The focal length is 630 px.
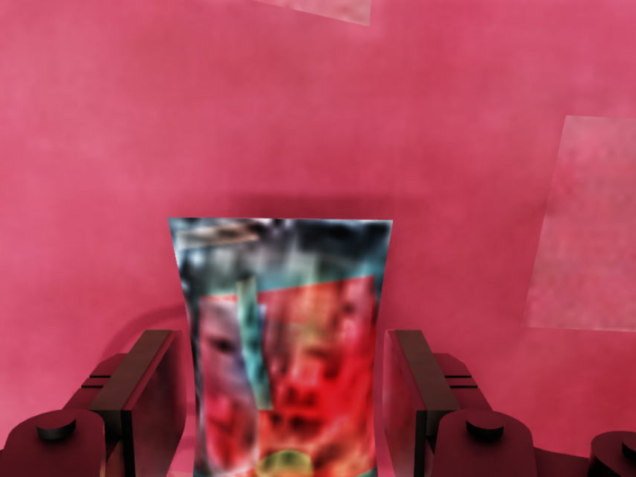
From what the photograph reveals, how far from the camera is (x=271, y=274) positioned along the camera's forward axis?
0.120 m

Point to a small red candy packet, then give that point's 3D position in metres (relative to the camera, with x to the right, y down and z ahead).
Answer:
(274, 415), at (-0.008, 0.034, 0.120)

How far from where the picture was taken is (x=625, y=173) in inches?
5.90

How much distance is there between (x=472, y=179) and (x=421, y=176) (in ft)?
0.039

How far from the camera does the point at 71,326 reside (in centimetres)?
15.5

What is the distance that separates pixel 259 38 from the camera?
141 mm

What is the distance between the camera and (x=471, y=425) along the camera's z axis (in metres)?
0.083

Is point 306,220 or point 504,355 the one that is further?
point 504,355

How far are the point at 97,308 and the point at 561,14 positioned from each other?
128mm

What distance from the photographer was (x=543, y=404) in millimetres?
163

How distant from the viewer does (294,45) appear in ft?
0.464

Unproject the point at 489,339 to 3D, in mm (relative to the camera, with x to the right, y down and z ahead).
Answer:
(43, 25, 159)

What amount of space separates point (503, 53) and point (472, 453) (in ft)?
0.317

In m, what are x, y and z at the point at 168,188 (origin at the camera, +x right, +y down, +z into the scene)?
(-0.035, -0.012, 0.148)

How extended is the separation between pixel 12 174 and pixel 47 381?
5.3 cm

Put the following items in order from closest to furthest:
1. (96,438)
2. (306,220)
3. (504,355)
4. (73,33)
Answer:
(96,438), (306,220), (73,33), (504,355)

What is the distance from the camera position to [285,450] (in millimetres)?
123

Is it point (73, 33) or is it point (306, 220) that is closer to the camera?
point (306, 220)
